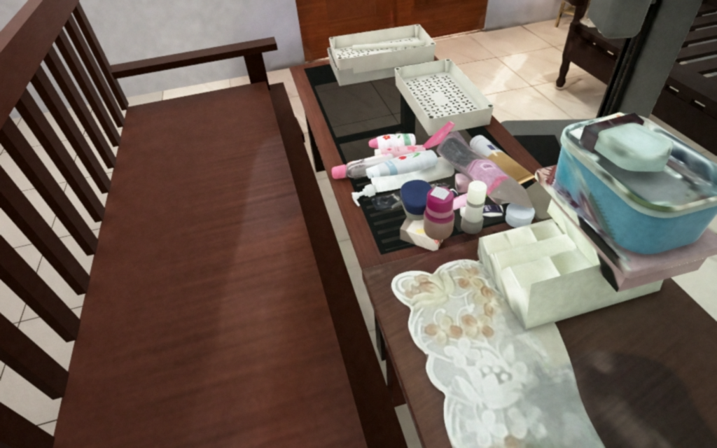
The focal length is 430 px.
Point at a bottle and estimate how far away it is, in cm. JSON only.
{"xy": [432, 223], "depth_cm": 83.3}
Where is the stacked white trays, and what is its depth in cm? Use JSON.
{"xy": [384, 35], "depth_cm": 152.1}
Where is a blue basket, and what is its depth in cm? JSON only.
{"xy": [621, 164], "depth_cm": 61.7}
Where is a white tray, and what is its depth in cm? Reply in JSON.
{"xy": [370, 75], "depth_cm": 142.5}
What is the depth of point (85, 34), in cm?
140.6
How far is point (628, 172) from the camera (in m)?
0.639
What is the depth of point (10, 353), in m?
0.700
